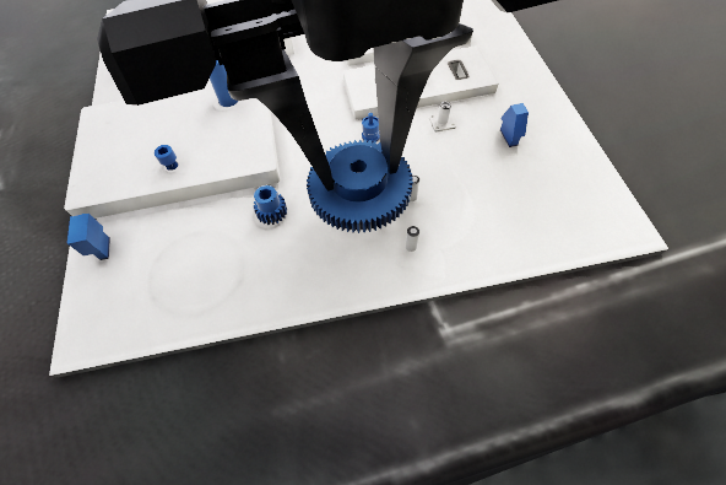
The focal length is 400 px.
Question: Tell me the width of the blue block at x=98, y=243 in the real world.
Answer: Around 28 millimetres

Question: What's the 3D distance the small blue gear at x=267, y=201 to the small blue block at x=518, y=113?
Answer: Around 180 millimetres

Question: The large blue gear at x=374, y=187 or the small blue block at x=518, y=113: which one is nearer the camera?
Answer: The large blue gear

